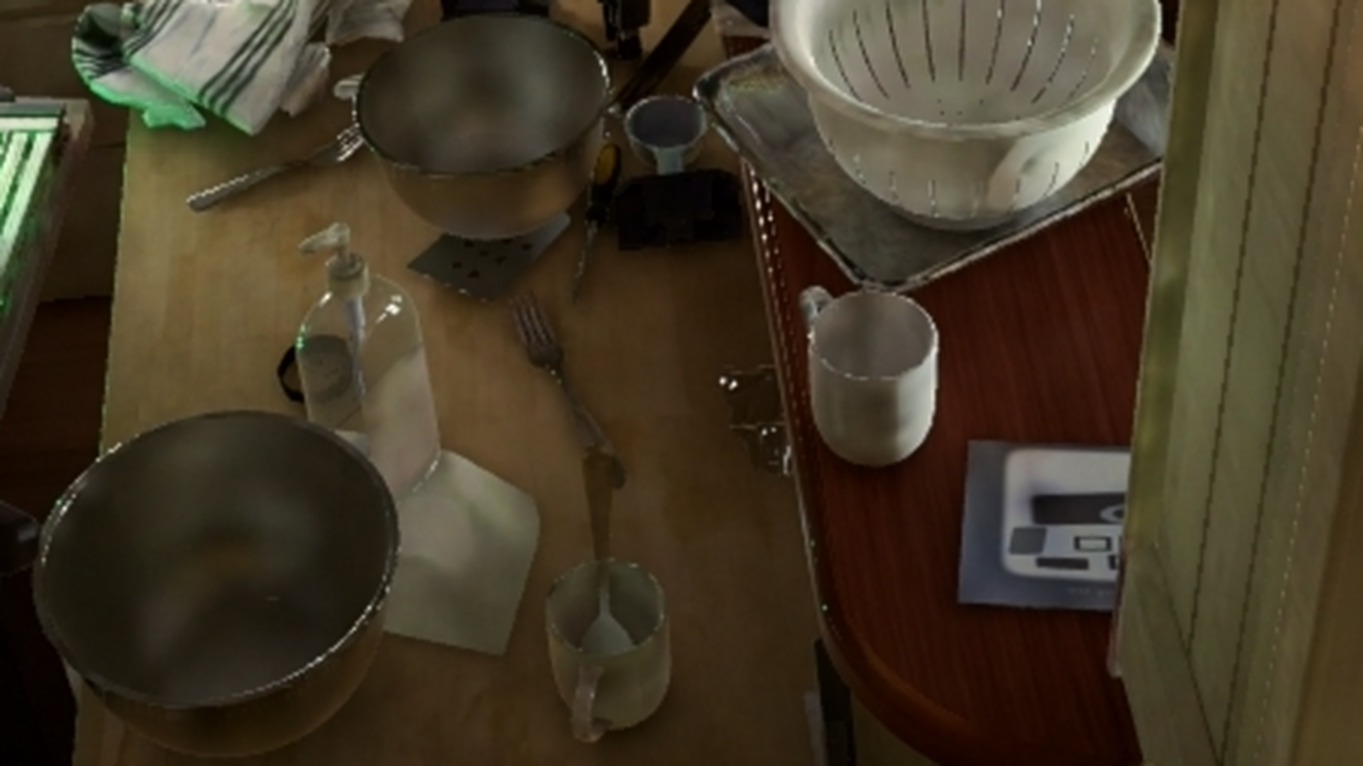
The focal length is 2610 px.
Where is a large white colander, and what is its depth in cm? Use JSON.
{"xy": [1011, 161], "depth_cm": 179.7}
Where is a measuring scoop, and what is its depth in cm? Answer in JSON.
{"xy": [719, 218], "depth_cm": 216.4}
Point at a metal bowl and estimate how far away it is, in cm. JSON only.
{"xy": [248, 511], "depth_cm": 193.9}
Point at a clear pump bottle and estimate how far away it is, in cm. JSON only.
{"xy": [339, 336], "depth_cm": 186.3}
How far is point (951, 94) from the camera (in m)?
1.980
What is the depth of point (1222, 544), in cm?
134.2
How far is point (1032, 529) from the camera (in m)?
1.699
